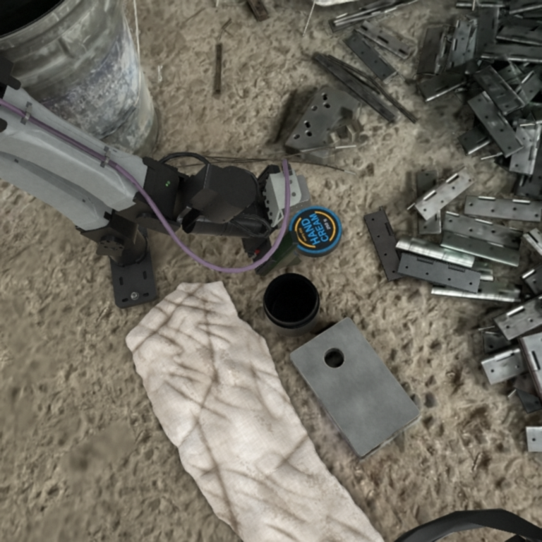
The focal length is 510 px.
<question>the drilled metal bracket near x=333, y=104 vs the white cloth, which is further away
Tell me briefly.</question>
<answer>It would be the drilled metal bracket.</answer>
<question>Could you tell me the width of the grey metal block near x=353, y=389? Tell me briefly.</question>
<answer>Just about 11.0 cm.</answer>
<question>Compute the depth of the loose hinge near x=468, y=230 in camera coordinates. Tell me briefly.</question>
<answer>82.5 cm from the camera.</answer>
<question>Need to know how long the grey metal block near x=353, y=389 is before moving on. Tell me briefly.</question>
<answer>About 17.3 cm.</answer>
